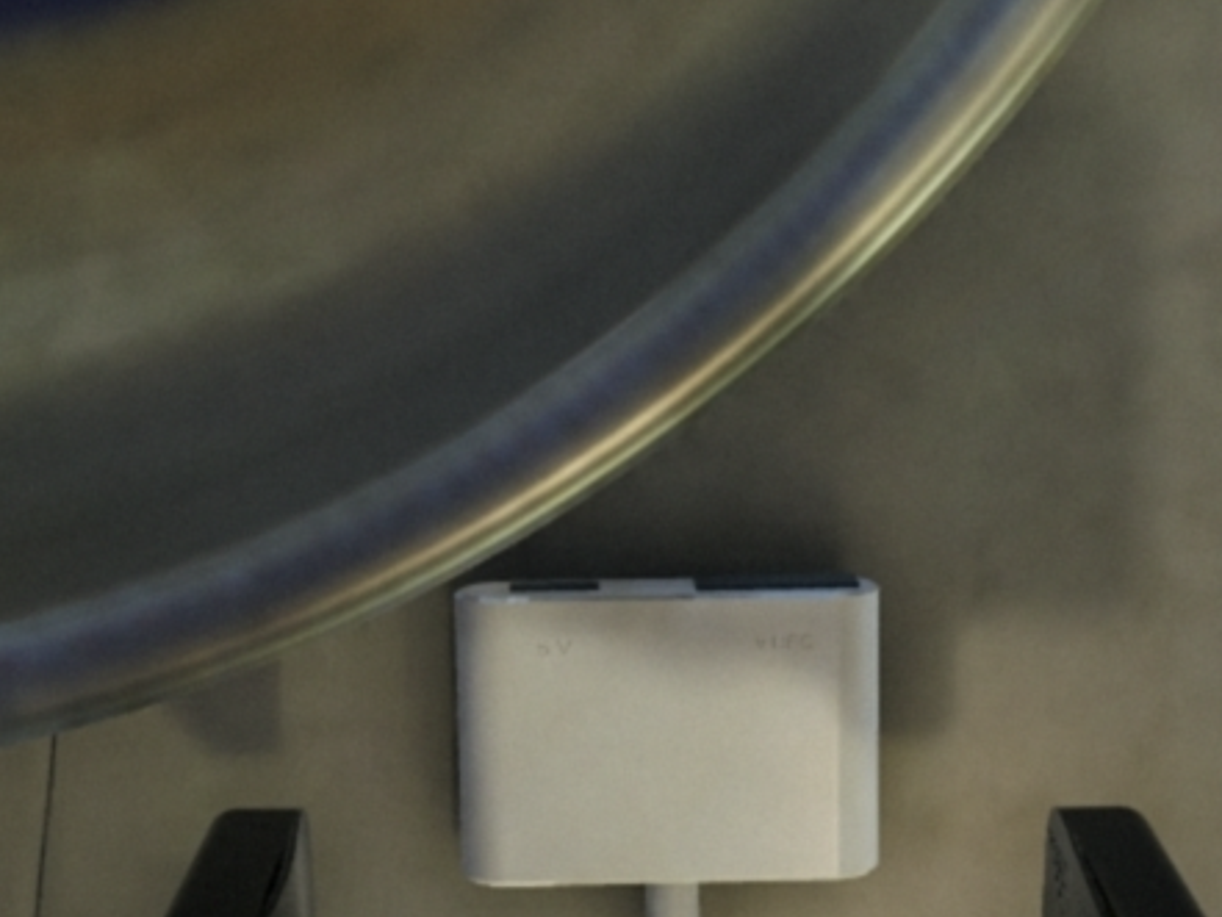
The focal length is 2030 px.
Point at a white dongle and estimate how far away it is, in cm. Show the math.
Pixel: (696, 741)
Edge pixels: (463, 846), (877, 835)
Size in pixels = sqrt((877 - 463)^2 + (846 - 835)^2) = 414 px
True size ≈ 3.7 cm
Depth = focal length * true size / size in pixels = 2030 * 3.7 / 414 = 18.1 cm
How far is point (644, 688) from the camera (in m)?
0.178
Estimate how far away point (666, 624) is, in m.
0.177
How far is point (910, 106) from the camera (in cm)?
10.6
